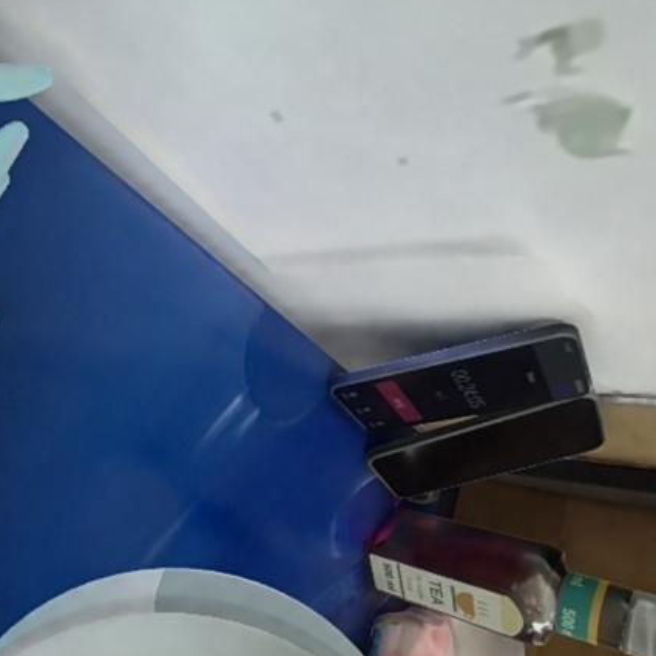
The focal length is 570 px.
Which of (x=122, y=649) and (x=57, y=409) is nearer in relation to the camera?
(x=122, y=649)

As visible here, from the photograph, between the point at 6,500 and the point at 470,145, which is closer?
the point at 6,500

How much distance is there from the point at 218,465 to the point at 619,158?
22.5 centimetres

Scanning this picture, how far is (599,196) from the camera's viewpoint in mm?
257

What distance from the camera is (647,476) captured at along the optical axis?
20.17 inches

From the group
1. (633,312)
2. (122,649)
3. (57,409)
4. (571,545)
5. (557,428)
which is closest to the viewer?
(122,649)

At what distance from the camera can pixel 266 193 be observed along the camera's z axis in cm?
30.6

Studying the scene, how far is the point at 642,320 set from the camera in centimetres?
33.3

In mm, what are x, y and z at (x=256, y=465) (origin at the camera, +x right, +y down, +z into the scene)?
(-45, 86, 341)

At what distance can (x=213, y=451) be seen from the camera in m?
0.309

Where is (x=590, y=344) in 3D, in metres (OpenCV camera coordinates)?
(0.149, 0.015, 0.371)

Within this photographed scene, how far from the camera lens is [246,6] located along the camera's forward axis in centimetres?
21.0

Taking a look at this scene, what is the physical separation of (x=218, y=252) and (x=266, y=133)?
0.127 m

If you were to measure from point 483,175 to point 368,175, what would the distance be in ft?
0.157

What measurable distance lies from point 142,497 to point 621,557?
462 mm

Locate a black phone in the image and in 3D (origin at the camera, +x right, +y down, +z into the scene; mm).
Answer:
[422, 474], at (72, 121, 465)

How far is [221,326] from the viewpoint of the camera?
1.030ft

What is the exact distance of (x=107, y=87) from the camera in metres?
0.259
